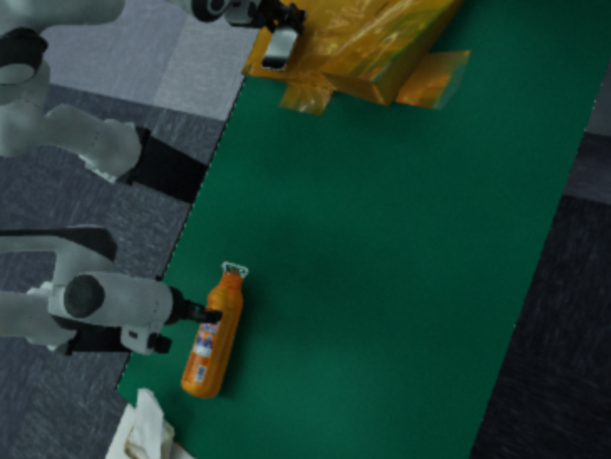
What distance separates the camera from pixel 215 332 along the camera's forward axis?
103.4cm

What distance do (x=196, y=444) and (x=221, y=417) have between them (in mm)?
91

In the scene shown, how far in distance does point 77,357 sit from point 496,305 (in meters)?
2.167

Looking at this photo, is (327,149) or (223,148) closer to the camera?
(327,149)

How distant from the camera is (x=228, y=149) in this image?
4.010 feet

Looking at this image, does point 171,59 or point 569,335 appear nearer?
point 569,335

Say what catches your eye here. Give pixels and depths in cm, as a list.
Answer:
- package (364, 29): 103.7 cm
- tissue (144, 434): 108.7 cm
- smartphone (287, 41): 115.3 cm
- orange bottle (215, 344): 103.1 cm

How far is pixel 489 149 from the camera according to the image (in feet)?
3.061

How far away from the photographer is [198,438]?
1073mm

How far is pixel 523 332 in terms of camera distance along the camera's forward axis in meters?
1.522

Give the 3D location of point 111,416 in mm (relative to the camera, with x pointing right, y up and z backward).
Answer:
(-909, -870, -2166)

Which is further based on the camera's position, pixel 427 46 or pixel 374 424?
pixel 427 46

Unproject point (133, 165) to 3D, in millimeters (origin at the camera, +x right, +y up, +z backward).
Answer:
(-490, 182, -1301)

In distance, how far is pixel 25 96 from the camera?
1014 mm

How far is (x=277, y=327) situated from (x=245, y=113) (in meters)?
0.556

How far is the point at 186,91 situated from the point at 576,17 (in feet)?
6.259

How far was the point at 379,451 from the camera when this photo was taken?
900mm

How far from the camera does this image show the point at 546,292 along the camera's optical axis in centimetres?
151.9
